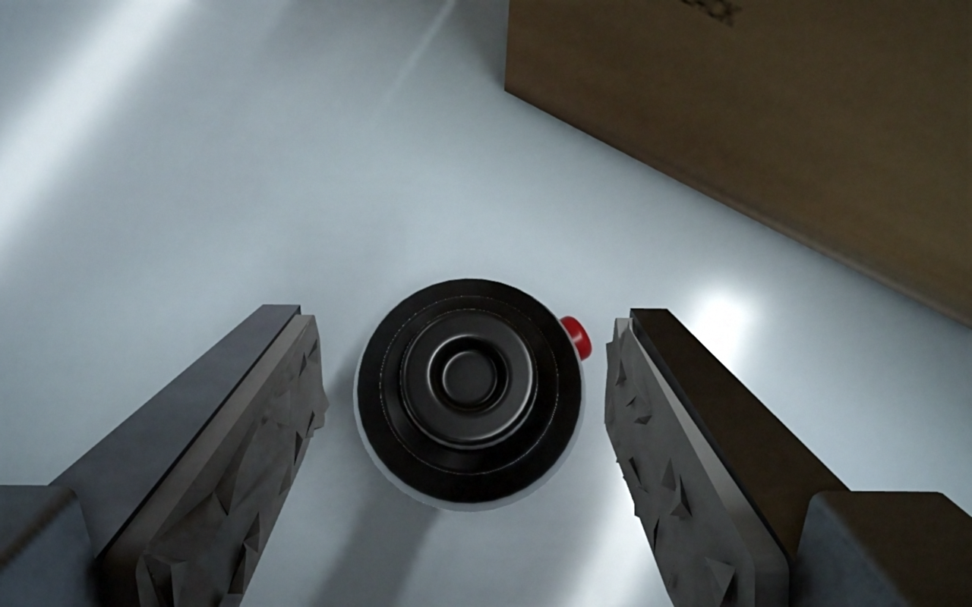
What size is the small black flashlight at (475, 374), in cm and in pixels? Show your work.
Physical span ≈ 3.7 cm
Opposite edges: (432, 506), (506, 284)
Span in the image = √((506 - 432)² + (506 - 284)²) = 234 px
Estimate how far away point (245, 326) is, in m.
0.064
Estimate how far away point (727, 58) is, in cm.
11.3
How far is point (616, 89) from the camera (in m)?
0.141
